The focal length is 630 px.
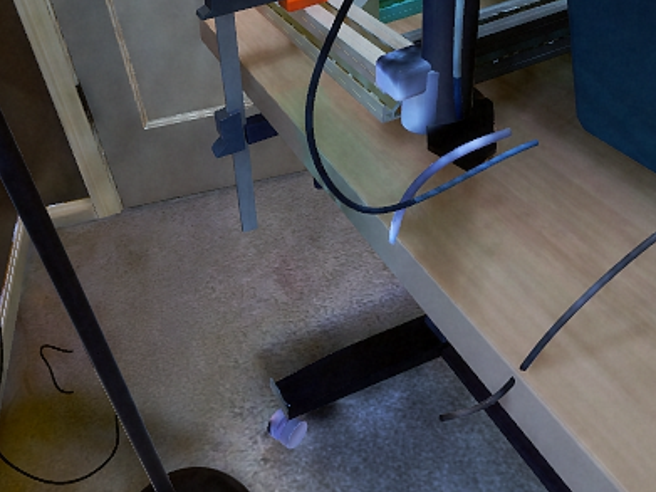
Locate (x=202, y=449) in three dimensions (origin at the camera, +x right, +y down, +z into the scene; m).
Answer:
(-0.209, 0.332, 1.028)

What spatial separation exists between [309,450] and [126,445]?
30.7 cm

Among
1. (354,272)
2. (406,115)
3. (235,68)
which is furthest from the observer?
(354,272)

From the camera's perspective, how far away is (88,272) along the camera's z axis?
4.420 ft

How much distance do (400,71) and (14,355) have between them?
1.097 meters

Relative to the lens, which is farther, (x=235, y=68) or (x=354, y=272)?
(x=354, y=272)

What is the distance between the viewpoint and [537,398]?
27.3 cm

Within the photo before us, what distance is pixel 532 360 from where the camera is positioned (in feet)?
0.915

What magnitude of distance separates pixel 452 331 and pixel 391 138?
0.148 m

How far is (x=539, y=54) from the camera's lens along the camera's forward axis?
467mm

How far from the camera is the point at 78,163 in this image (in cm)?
137.4

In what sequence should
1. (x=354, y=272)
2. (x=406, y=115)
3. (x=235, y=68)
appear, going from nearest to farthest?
(x=406, y=115), (x=235, y=68), (x=354, y=272)

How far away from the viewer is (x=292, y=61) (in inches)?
20.04

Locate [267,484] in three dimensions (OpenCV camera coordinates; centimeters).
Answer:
(-9.7, 36.6, 98.2)

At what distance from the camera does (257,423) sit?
1058mm

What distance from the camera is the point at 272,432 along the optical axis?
1.008m

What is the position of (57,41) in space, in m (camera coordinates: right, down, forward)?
(-0.545, -0.413, 1.187)

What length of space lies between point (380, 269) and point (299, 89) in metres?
0.856

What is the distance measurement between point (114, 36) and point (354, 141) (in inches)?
38.95

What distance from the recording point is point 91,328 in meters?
0.576

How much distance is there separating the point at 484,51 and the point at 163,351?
0.912m
